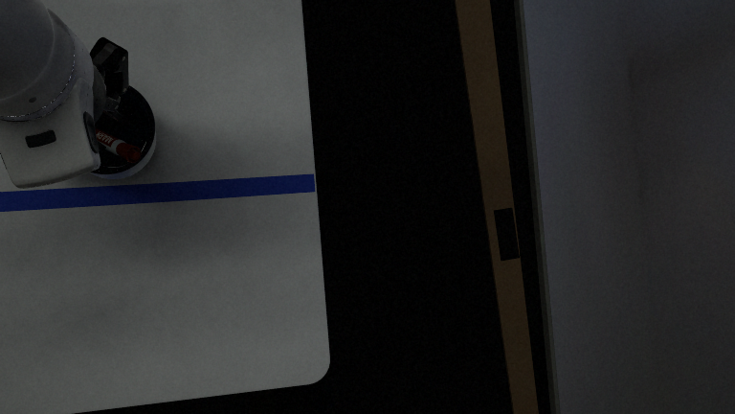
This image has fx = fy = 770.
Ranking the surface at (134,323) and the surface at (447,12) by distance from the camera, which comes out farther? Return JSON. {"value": "surface at (447,12)"}
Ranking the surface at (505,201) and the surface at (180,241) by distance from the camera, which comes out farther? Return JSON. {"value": "surface at (505,201)"}
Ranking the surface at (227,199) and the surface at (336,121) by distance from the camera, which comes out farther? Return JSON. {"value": "surface at (336,121)"}
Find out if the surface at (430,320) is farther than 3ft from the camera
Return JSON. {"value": true}
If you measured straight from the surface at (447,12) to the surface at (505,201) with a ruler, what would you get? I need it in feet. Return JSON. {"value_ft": 1.5}
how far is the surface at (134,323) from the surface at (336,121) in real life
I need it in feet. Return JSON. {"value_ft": 3.0}
